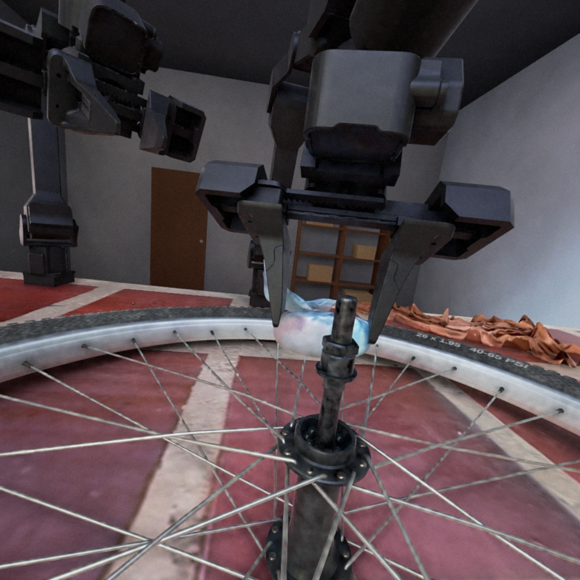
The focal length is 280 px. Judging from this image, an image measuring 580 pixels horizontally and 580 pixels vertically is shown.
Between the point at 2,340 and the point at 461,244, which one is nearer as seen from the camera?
the point at 461,244

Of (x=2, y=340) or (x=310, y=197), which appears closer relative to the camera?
(x=310, y=197)

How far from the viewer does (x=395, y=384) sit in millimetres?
343

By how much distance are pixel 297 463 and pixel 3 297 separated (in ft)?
2.066

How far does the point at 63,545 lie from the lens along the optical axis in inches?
5.52

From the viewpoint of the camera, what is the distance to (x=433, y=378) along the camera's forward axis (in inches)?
14.63

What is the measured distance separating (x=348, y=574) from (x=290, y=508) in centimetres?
4.8

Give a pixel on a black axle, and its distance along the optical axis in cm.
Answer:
(343,346), 11.5 cm

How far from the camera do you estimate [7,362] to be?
23.1 centimetres

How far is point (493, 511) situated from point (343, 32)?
1.166ft

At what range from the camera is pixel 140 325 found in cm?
32.4

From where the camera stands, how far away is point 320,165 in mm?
168

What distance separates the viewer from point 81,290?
22.85 inches

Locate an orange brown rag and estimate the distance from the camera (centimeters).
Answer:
(498,328), 54.6 centimeters

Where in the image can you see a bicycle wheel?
[289,545]

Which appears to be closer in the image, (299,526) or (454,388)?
(299,526)

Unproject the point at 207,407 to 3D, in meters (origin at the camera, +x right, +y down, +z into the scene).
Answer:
(-0.077, 0.109, 0.258)

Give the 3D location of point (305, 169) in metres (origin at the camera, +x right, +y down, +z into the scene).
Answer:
(0.009, -0.073, 0.168)

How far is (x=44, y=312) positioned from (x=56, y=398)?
0.896ft

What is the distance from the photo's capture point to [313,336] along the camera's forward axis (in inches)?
6.24
